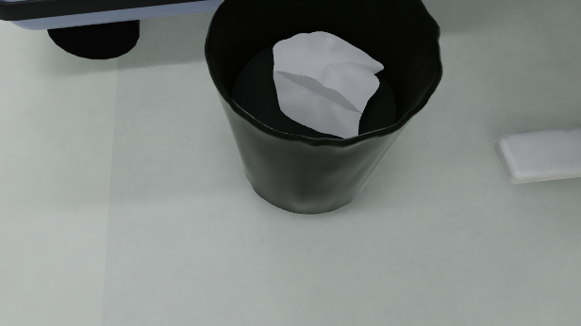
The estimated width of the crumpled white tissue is five inches.
